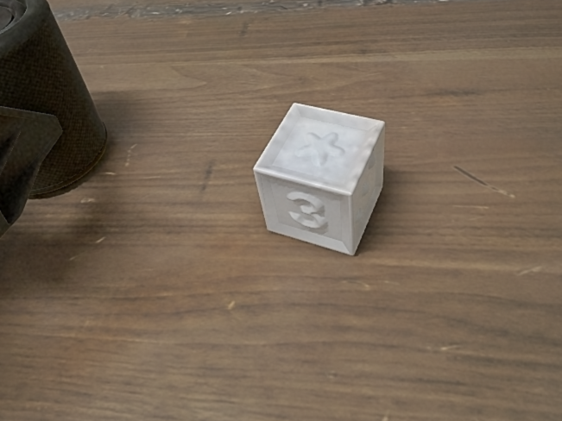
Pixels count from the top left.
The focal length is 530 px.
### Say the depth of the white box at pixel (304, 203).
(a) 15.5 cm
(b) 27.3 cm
(b) 27.3 cm

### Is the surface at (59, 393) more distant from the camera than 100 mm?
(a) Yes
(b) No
(a) Yes

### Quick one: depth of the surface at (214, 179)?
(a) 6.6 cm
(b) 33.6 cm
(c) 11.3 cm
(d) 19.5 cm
(b) 33.6 cm

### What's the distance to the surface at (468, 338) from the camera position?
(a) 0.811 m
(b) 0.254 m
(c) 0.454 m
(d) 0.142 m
(b) 0.254 m

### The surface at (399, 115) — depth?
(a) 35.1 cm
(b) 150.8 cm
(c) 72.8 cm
(a) 35.1 cm

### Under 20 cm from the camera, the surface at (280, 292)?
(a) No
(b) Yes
(a) No

